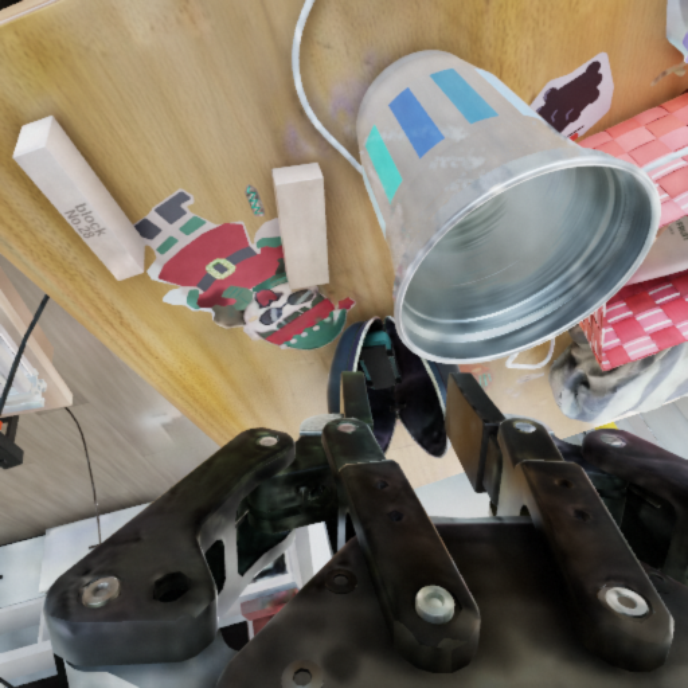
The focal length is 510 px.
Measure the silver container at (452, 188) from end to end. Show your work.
Physical size ≈ 12.1 cm
Endpoints: (360, 154), (600, 307)
Size in the image = √((600 − 360)² + (307 − 154)²) = 285 px
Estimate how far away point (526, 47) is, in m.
0.25
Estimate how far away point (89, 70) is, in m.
0.21
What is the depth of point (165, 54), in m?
0.21
